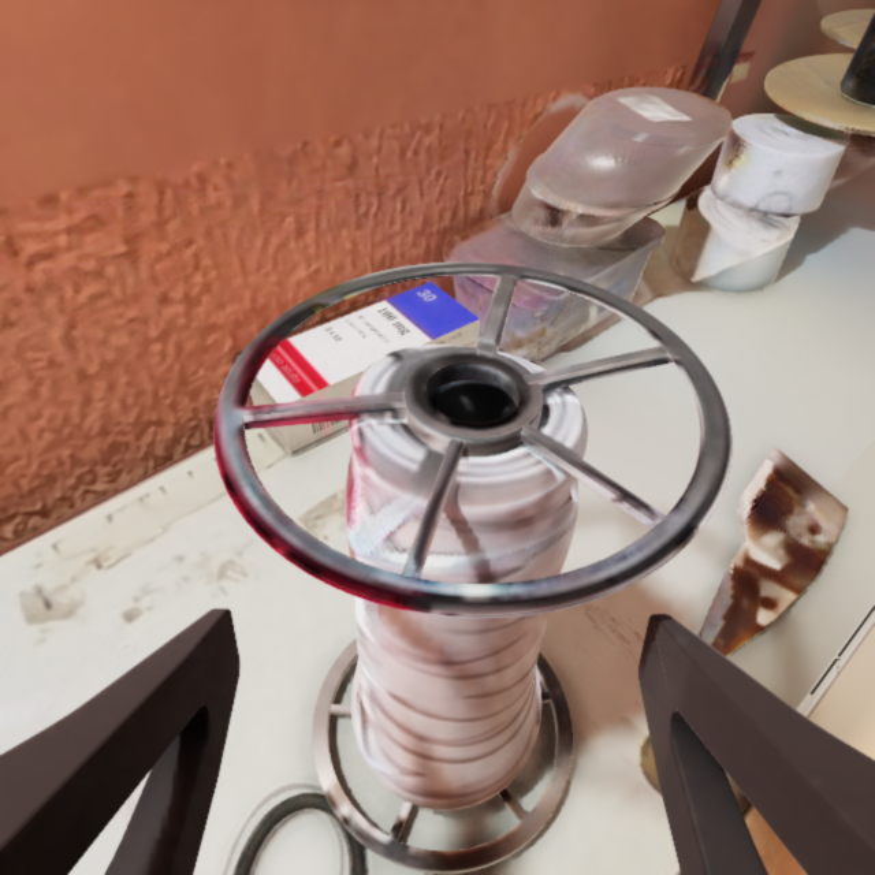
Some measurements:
Compute the displacement from the fingertips to the translucent plastic container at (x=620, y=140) in the end-effector frame. -> right: 7.9 centimeters / up: 6.2 centimeters / forward: 23.4 centimeters
Should the jaws be shifted right to match up with the white roll at (x=722, y=235)? (Y/N) -> Y
Would the gripper still be short of the white roll at (x=722, y=235) after advancing 64 centimeters in the direction it points? (Y/N) -> N
Quick check: fingertips to the brown white scrap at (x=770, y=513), along the approach axis, how far? -> approx. 14.5 centimeters
to reach the spot at (x=436, y=346) the gripper should move how much each direction in its frame -> left: 0.1 centimeters / up: 3.5 centimeters / forward: 4.7 centimeters
Should the jaws be shifted right to match up with the brown white scrap? (Y/N) -> Y
How much space is there between your fingertips and the spot at (x=487, y=445)? -> approx. 3.4 centimeters
